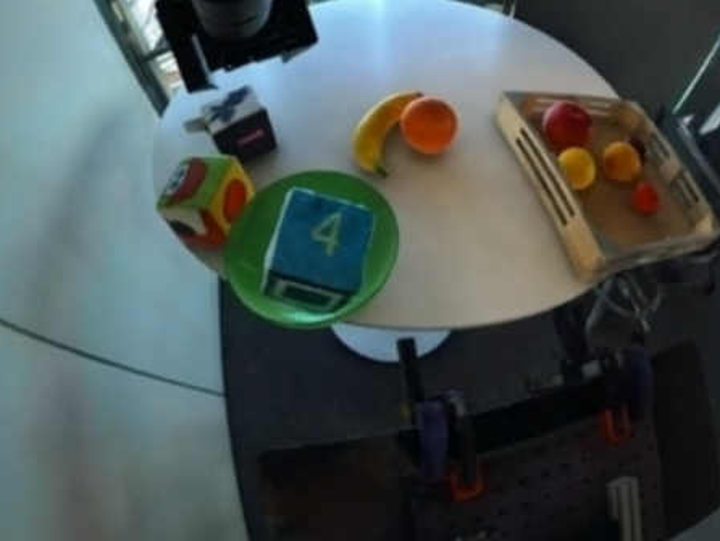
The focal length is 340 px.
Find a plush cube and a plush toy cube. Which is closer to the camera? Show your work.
Plush cube: at (255, 134), depth: about 38.3 cm
Plush toy cube: at (322, 244), depth: about 26.7 cm
Compare the depths: 26.7 < 38.3
Closer to the camera: plush toy cube
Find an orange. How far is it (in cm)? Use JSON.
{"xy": [435, 120], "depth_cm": 35.5}
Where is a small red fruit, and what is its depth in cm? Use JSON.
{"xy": [643, 192], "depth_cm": 34.6}
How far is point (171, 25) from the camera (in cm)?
18.3
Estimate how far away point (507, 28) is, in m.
0.57
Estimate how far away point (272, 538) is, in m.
0.29
